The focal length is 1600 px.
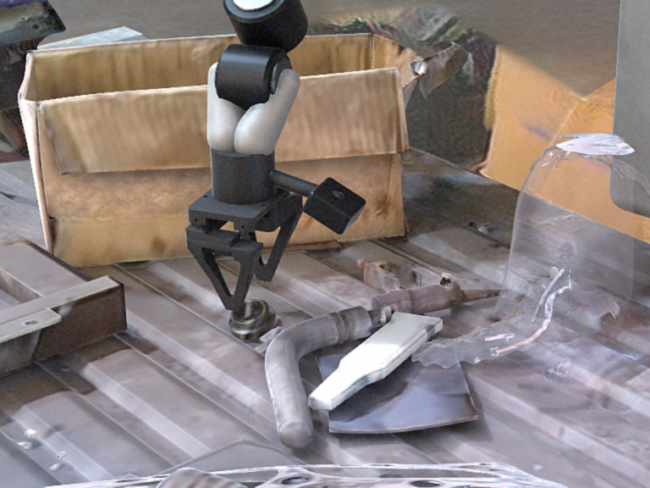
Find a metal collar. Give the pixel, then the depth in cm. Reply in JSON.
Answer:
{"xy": [248, 329], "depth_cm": 146.8}

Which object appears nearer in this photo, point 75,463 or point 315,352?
point 75,463

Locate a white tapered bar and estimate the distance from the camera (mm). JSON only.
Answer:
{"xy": [399, 338], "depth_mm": 1407}

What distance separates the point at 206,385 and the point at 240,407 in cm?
5.1

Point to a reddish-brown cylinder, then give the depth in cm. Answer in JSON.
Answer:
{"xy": [393, 302], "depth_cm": 147.0}

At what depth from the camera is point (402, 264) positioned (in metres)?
1.596

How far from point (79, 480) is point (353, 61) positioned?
680 millimetres

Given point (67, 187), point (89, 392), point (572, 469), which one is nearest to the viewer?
point (572, 469)

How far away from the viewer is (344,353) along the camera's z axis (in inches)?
55.81

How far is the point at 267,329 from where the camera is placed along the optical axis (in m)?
1.470

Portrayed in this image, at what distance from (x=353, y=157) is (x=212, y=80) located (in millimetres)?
247

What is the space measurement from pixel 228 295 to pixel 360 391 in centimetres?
16.2

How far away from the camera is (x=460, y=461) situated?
128.0 cm

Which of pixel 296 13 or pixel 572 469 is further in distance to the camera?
pixel 296 13

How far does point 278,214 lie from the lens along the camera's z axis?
1424 mm

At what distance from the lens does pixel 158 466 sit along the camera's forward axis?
4.152 ft

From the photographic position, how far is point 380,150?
158.4 cm

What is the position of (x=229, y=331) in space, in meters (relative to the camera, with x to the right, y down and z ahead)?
(-0.088, 0.081, 1.489)

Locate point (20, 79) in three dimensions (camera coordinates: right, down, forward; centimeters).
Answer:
(-36.7, -19.8, 192.9)

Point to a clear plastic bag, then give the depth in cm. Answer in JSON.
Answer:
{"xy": [568, 231], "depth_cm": 141.0}

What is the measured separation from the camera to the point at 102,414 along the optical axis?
1.340 metres
